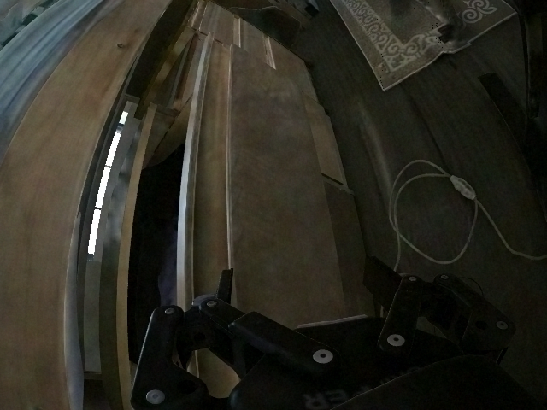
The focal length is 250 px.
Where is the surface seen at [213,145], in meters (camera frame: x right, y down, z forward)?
(-0.064, -0.063, 0.258)

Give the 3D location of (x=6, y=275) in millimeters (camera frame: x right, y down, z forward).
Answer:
(-246, 65, 131)

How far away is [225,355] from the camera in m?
0.10

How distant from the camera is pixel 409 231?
0.72 meters

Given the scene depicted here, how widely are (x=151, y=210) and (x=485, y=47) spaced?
1.19m

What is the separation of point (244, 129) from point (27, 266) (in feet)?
0.91

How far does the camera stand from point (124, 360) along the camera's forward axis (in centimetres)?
26.2

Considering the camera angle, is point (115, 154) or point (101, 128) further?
point (115, 154)

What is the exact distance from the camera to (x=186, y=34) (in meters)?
0.68

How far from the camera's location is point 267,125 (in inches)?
12.49

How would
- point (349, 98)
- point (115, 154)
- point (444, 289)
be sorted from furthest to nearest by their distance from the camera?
1. point (115, 154)
2. point (349, 98)
3. point (444, 289)

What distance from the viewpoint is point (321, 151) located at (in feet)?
2.82

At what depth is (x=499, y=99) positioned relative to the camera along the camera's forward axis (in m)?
0.46

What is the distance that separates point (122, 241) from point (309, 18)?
1813 mm

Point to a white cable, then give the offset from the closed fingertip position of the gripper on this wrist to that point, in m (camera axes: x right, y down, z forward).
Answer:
(458, 183), offset (0.523, -0.107, 0.430)

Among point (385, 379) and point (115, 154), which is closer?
point (385, 379)

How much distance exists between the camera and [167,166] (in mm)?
495

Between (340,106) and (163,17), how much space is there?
1.28 metres
